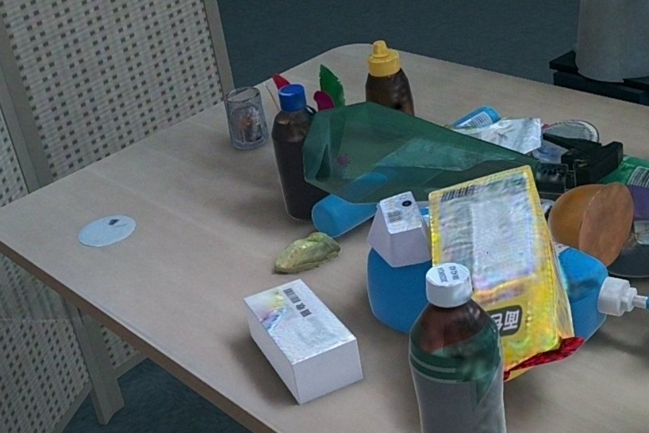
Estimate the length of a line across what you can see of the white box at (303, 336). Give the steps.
True size ≈ 8.0 cm
Edge pixels: (269, 362), (334, 315)
Size in pixels = √((334 - 269)² + (362 - 315)²) = 80 px
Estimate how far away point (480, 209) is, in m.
0.94
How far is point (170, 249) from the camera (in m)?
1.26
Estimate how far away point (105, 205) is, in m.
1.40
